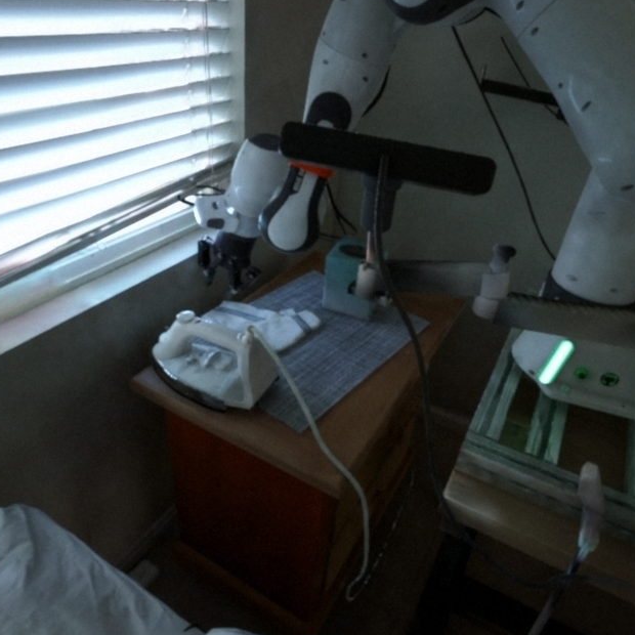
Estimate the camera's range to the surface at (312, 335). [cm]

approx. 104.9 centimeters

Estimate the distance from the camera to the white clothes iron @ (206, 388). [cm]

approx. 83.9 centimeters

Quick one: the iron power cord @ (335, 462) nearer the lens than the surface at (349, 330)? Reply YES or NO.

YES

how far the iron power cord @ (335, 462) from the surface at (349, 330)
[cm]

approx. 38.1 centimeters

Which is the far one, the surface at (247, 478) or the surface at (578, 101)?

the surface at (247, 478)

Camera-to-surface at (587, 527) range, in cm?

approx. 53.7 centimeters

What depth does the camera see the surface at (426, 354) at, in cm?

approx. 102.6 centimeters

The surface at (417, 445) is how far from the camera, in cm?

approx. 164.5 centimeters

